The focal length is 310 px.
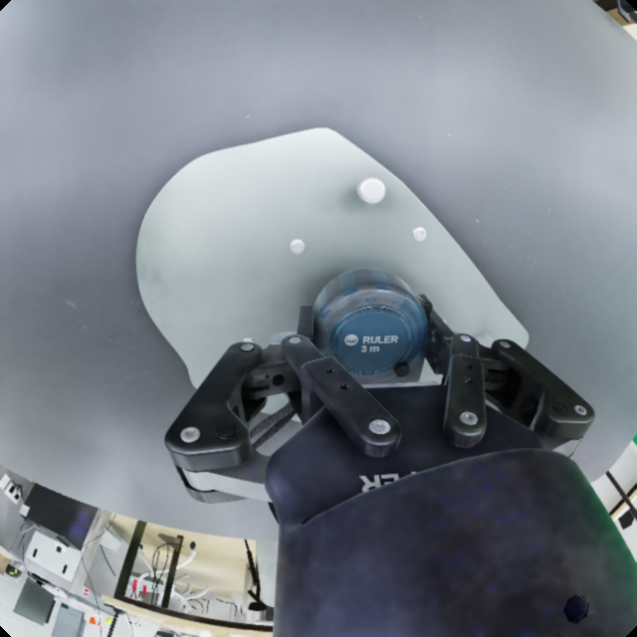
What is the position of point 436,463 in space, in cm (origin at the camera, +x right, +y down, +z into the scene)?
(3.0, 3.7, 6.7)

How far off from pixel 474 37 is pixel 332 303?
0.670ft

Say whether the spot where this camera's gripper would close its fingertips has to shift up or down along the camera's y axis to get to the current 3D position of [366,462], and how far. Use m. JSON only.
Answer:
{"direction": "down", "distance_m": 0.035}

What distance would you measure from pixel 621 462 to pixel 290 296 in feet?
5.787

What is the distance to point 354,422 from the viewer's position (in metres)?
0.074

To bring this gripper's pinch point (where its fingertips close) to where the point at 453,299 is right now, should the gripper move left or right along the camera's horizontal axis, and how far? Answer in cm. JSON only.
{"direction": "right", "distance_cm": 5.9}

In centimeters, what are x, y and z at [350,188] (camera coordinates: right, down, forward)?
(1.7, -6.9, 15.1)

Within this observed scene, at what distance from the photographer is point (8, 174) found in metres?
0.136

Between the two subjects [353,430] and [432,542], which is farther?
[353,430]

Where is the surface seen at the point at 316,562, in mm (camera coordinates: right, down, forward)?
(0, 37, 36)

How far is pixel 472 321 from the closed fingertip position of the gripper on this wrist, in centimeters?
7.9

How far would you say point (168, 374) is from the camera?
219 mm

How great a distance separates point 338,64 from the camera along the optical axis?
0.442ft

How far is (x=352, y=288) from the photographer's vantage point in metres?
0.137

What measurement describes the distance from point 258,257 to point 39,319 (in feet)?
0.727

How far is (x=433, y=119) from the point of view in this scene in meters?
0.150

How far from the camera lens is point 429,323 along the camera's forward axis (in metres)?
0.149

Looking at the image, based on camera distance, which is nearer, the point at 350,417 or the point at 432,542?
the point at 432,542

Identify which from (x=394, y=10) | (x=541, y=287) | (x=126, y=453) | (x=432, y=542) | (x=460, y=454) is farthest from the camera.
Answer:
(x=126, y=453)

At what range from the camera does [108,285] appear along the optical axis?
0.185 meters

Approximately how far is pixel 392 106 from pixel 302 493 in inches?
7.56

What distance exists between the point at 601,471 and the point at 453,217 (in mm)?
667

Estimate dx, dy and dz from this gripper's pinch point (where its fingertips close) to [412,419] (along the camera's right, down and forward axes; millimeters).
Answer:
(1, 29, -89)

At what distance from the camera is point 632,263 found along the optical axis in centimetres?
19.2

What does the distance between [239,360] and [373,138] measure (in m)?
0.144

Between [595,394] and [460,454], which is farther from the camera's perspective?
[595,394]

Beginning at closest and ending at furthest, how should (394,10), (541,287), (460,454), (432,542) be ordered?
(432,542) → (460,454) → (394,10) → (541,287)
